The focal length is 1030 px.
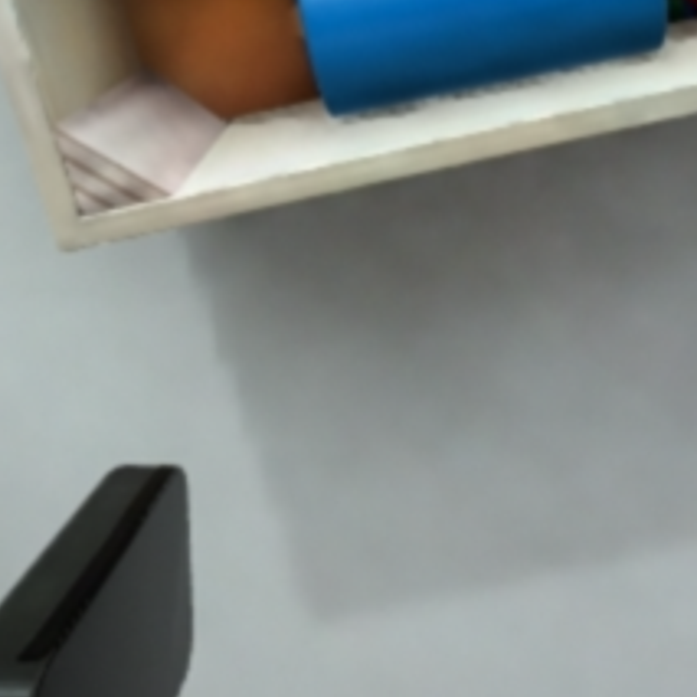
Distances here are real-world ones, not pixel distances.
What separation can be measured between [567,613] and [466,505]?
39 mm

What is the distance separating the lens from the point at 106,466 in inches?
9.59

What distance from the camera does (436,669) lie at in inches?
10.38

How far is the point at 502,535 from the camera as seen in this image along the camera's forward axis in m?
0.248

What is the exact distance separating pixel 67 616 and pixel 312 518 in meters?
0.171

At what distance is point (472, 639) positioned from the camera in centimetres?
26.0

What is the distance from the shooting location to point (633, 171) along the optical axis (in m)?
0.211

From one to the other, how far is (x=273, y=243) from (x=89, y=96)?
0.062 m

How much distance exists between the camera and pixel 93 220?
0.155 meters

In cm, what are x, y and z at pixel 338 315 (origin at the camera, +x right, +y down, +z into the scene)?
(-0.2, -0.8, 22.7)

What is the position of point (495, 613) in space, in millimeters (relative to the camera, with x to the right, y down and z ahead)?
(36, 62, 257)

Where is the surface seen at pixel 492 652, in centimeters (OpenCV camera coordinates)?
(3.6, 7.2, 26.1)

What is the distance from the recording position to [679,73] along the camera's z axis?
0.492 feet

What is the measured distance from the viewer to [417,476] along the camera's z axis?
242 millimetres

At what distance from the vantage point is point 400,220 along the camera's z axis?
217 mm
